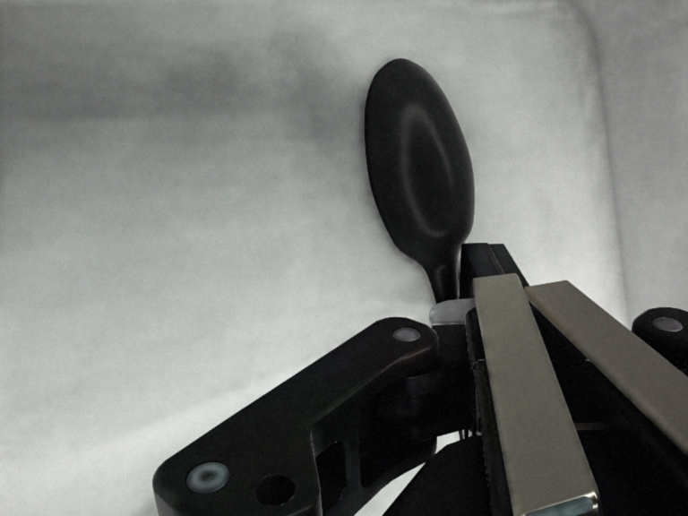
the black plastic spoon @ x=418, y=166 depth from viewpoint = 15.8 cm
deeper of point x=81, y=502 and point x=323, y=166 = point x=323, y=166
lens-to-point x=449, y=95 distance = 17.9 cm
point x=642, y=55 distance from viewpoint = 20.5 cm
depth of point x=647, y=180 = 21.1 cm
